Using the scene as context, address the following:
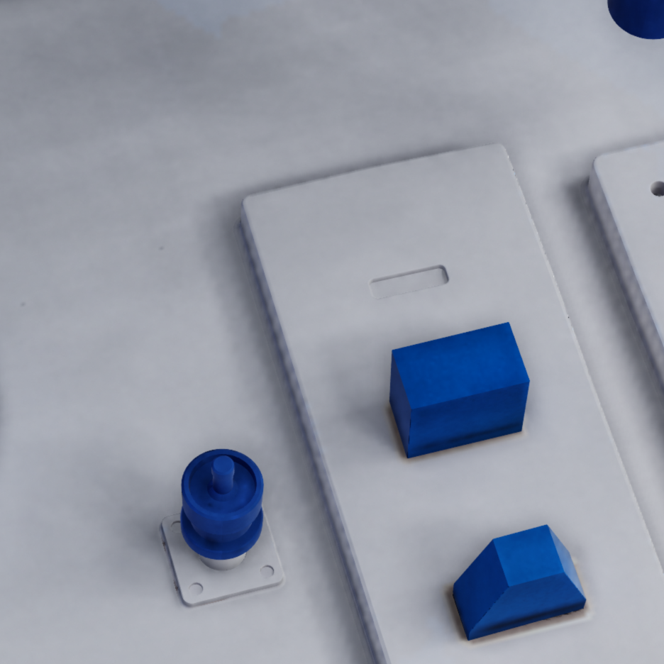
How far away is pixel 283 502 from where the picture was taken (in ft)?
1.469

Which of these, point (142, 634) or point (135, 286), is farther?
point (135, 286)

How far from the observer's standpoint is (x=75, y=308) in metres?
0.467

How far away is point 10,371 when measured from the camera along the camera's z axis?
0.460 meters

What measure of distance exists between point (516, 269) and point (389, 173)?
0.100 ft

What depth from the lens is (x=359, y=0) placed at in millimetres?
505

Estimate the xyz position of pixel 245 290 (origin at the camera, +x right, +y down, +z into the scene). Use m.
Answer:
(-0.016, -0.008, 0.470)

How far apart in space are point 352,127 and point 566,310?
0.056m

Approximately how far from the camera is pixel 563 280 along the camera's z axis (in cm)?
47.3

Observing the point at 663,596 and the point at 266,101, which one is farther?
the point at 266,101

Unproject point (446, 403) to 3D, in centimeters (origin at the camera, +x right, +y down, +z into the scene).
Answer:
(1.9, 1.2, 43.0)

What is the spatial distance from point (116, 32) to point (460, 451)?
0.379 ft

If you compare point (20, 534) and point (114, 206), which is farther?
point (114, 206)

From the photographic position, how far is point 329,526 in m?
0.445

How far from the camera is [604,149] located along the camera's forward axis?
48.8 cm

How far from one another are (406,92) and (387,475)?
0.088 metres

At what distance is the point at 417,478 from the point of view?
1.447 feet
